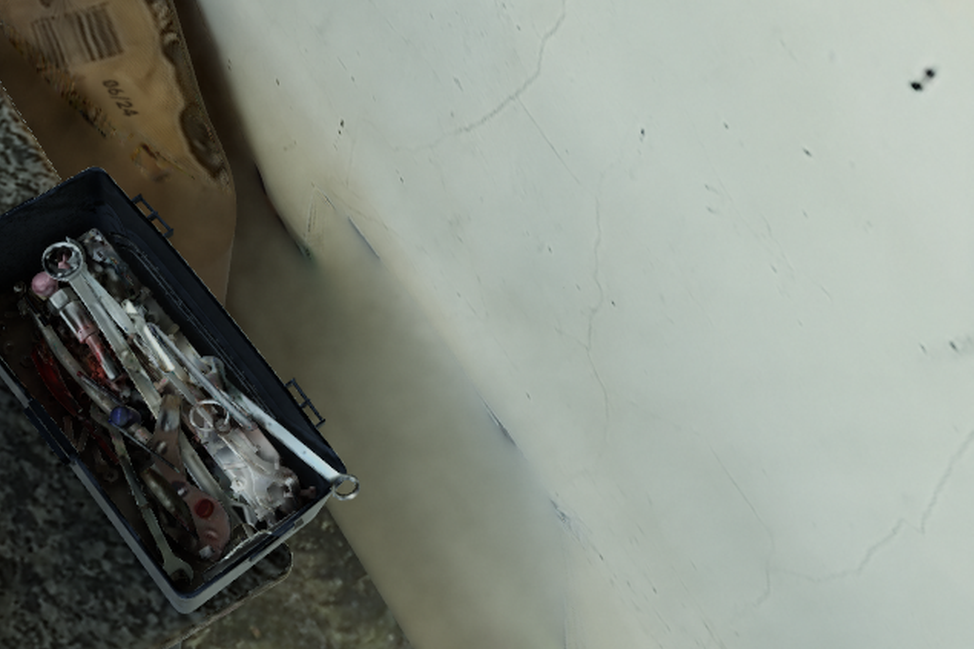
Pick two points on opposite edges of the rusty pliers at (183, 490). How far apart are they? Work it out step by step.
Real span: about 10.8 cm
Opposite edges: (156, 425), (212, 559)
Apparent span = sqrt((212 - 156)^2 + (559 - 425)^2) = 145 px
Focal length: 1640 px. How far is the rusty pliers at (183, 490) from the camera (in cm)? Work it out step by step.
Distance from the camera = focal length * real span / apparent span = 1640 * 10.8 / 145 = 122.2 cm
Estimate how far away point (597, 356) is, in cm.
114.7
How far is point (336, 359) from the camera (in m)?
1.697
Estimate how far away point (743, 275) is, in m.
0.931
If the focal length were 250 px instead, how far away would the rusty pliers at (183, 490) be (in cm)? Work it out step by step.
Distance from the camera = focal length * real span / apparent span = 250 * 10.8 / 145 = 18.6 cm
